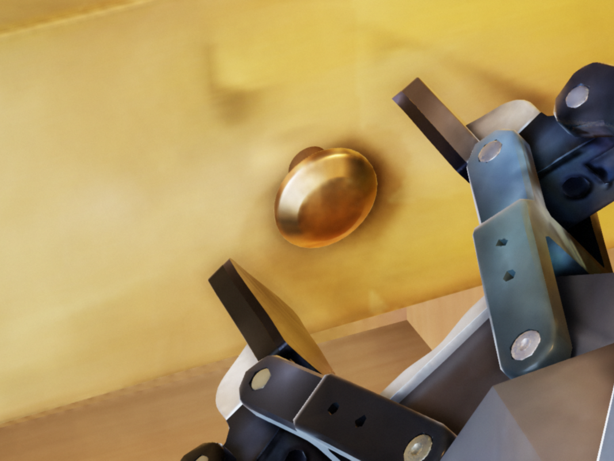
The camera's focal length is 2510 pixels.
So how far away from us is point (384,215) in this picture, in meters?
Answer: Estimated at 0.530 metres.
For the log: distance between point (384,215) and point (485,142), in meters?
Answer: Just about 0.069 metres.
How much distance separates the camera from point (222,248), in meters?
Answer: It's 0.518 metres away.
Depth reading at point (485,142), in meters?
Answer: Looks like 0.464 metres.
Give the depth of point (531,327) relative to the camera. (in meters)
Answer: Its depth is about 0.417 metres.
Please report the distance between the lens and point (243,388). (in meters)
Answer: The camera is 0.469 metres from point (243,388).
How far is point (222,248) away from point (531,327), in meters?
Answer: It's about 0.116 metres.
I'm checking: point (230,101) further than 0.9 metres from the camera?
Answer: no
